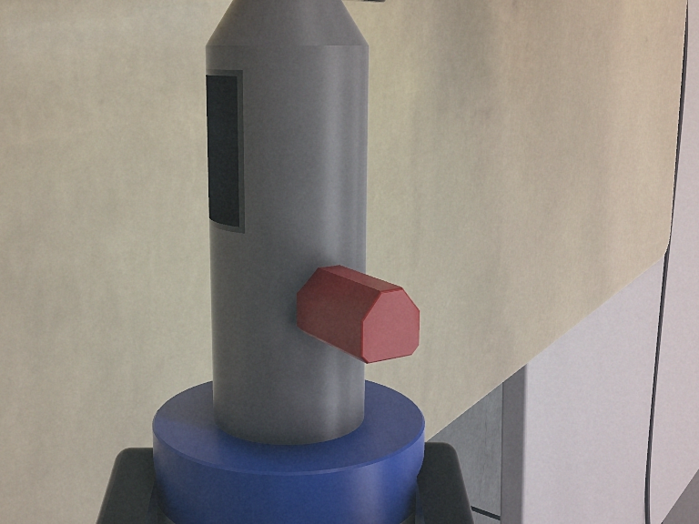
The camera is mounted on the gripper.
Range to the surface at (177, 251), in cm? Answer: 28.3 cm.
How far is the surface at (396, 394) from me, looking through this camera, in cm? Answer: 13.5 cm.
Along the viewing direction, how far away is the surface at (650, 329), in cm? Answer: 116.7 cm.
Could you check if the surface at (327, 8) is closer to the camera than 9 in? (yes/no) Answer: Yes.
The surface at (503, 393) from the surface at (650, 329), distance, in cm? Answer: 35.9 cm.
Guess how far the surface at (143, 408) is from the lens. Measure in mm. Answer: 280 mm.
